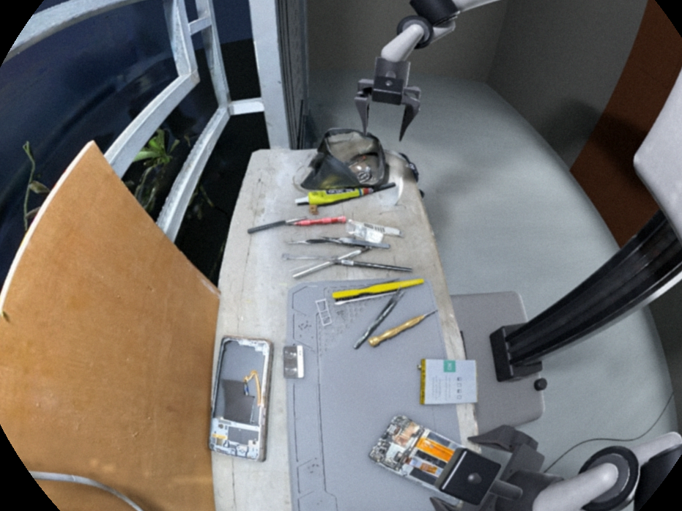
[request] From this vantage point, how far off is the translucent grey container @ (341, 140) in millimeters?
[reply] 556
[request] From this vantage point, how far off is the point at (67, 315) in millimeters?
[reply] 130
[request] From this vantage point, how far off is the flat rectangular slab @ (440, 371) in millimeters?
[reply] 340
